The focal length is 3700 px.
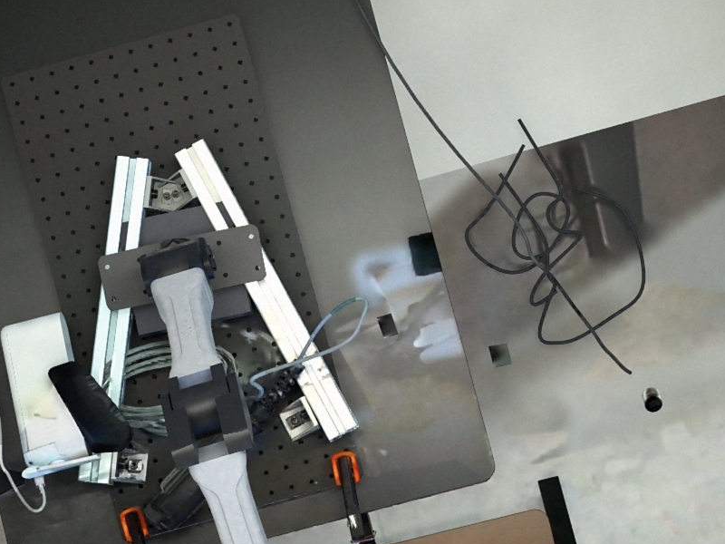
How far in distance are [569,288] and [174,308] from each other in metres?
1.107

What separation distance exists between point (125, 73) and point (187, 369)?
0.523 meters

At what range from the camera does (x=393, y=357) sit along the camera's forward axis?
14.924 feet

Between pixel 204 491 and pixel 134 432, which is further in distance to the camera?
pixel 134 432

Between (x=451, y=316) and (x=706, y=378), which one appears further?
(x=706, y=378)

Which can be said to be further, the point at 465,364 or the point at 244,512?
the point at 465,364

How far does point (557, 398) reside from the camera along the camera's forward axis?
528.0 cm

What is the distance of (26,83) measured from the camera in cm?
459.9

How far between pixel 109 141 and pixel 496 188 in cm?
89.2

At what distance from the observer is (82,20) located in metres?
4.616

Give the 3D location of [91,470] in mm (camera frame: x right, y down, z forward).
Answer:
(-330, 241, 4503)

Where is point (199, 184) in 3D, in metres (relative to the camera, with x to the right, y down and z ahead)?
(-0.199, -0.107, 4.534)

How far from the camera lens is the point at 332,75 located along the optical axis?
4.591 metres

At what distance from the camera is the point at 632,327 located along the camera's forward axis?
528.5 centimetres

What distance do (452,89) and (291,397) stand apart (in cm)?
92.9

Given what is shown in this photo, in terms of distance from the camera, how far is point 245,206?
4.567 meters

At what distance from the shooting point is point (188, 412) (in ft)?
13.692
